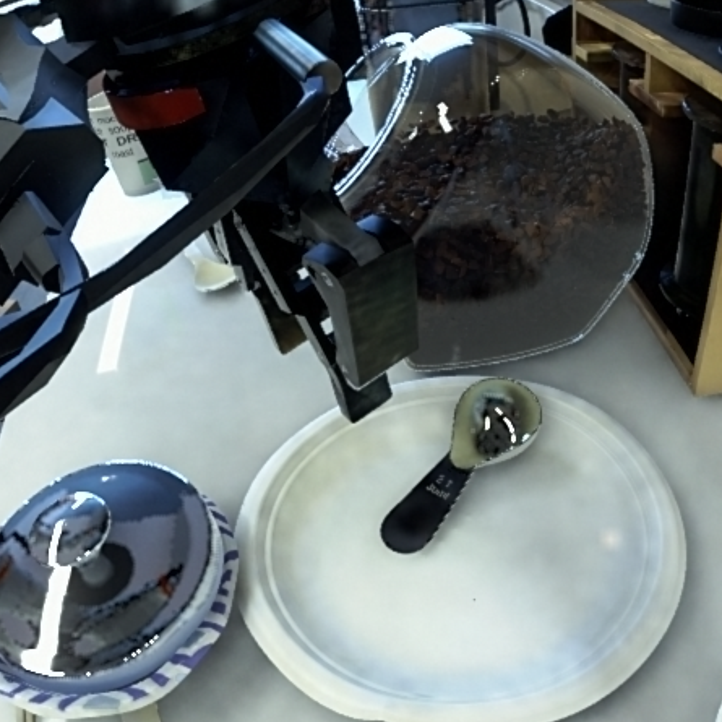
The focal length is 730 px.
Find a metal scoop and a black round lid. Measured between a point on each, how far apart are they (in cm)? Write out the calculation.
Metal scoop: at (485, 411), depth ≈ 42.0 cm
Black round lid: at (717, 21), depth ≈ 36.1 cm
Offset across the image ≈ 27.9 cm
Depth offset = 42.0 - 36.1 = 5.9 cm
Straight-line distance = sqrt(offset across the image^2 + depth offset^2) = sqrt(27.9^2 + 5.9^2) = 28.5 cm
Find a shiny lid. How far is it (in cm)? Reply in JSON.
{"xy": [125, 570], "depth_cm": 31.7}
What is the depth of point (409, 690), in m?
0.307
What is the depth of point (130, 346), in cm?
52.9
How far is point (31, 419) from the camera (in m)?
0.483
